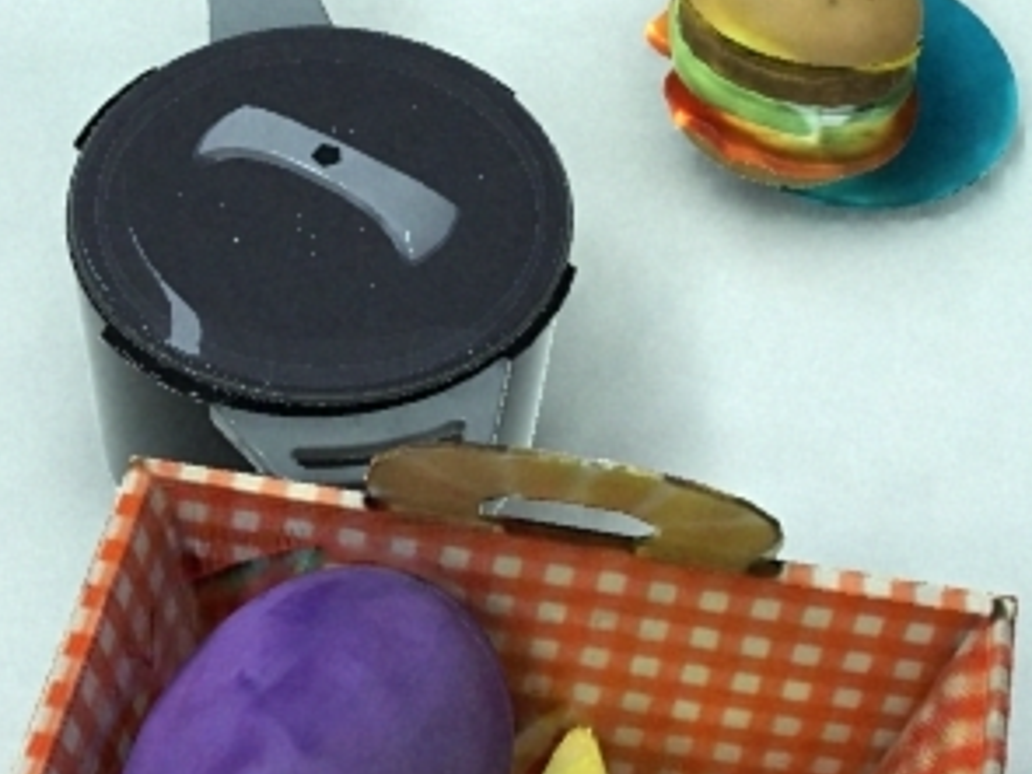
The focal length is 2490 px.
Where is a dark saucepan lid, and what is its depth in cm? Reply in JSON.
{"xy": [425, 211], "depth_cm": 55.0}
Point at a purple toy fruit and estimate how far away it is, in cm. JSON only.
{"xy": [393, 688], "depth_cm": 46.2}
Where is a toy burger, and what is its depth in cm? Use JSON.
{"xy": [799, 50], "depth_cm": 66.2}
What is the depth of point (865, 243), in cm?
69.9
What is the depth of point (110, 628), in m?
0.474
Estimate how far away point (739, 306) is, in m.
0.675
